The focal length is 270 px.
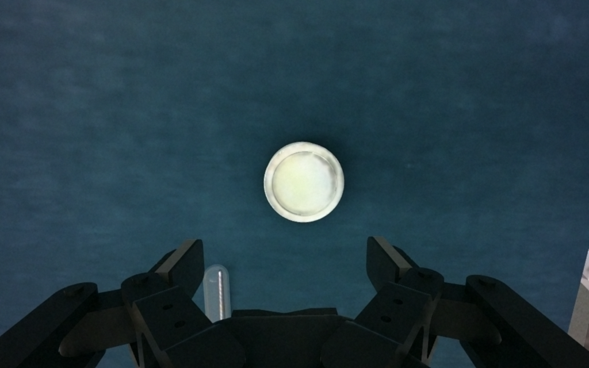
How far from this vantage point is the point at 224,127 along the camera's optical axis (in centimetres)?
22.1

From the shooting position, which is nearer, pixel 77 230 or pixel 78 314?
pixel 78 314

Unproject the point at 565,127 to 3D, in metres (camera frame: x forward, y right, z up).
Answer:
(0.233, 0.230, 0.048)

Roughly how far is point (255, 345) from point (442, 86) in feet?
0.770

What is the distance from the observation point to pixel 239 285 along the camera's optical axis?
24.5 cm

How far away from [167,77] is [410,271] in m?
0.213

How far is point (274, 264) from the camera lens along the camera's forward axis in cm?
24.3

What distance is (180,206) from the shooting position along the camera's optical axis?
0.757ft

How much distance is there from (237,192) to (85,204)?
126mm

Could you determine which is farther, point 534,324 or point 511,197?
point 511,197

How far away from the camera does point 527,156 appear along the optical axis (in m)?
0.236

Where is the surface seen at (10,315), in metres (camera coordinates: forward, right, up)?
(0.241, -0.250, -0.116)

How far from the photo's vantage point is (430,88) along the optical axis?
0.222 metres

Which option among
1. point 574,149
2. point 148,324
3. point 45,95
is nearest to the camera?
point 148,324

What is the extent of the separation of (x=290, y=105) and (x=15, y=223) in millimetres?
247

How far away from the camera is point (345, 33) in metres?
0.212

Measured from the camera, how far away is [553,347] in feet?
0.212
